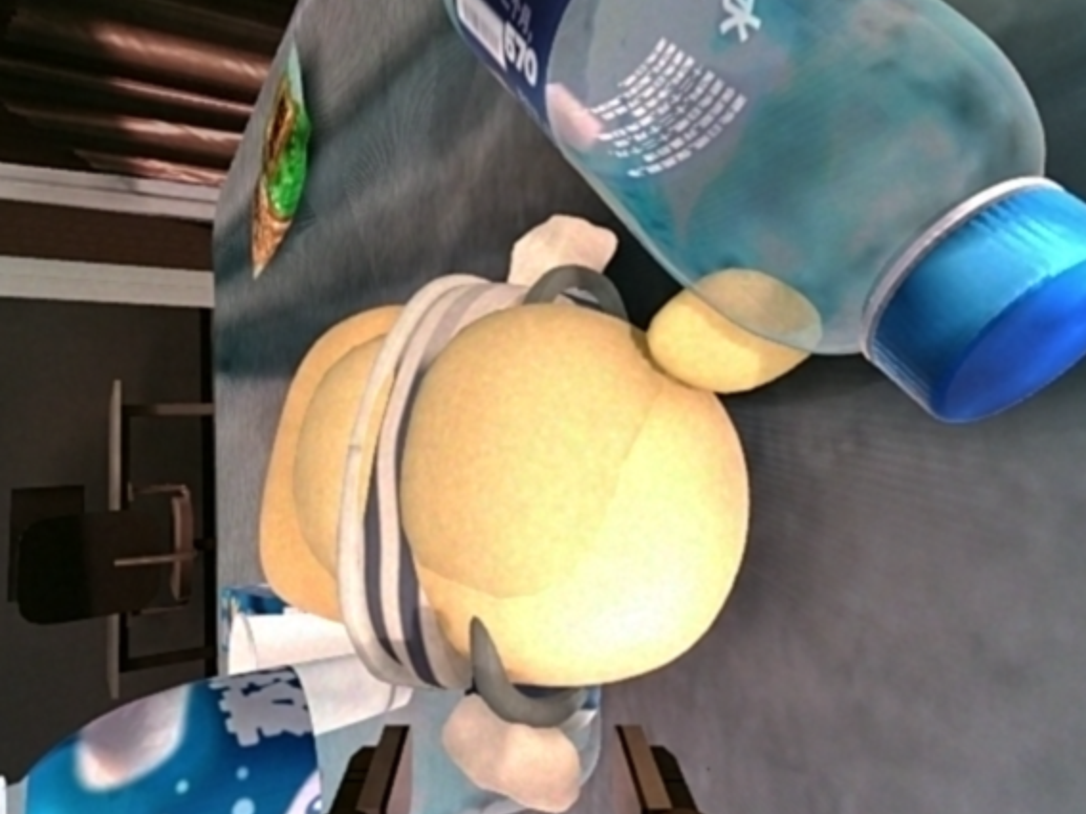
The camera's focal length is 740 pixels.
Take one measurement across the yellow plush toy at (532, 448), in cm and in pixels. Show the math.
True size ≈ 13.1 cm
Edge pixels: (391, 684), (621, 302)
Size in the image = √((621 - 391)² + (684 - 302)²) = 446 px
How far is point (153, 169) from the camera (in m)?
1.168
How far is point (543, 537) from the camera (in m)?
0.156
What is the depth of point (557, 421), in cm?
15.9
